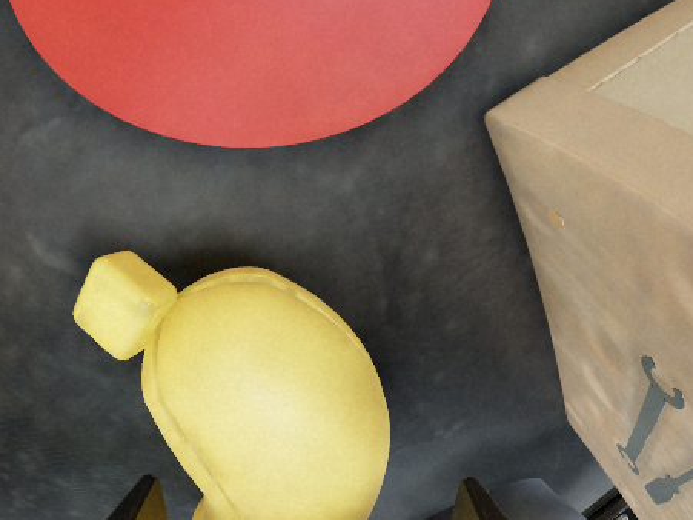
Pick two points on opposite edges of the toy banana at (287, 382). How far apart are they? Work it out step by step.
Physical size: about 2.8 cm
Edges: (167, 444), (362, 344)
Size in pixels = sqrt((362 - 167)^2 + (444 - 344)^2) = 219 px
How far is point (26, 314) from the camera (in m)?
0.062
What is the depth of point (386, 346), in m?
0.088
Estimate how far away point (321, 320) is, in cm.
5.3
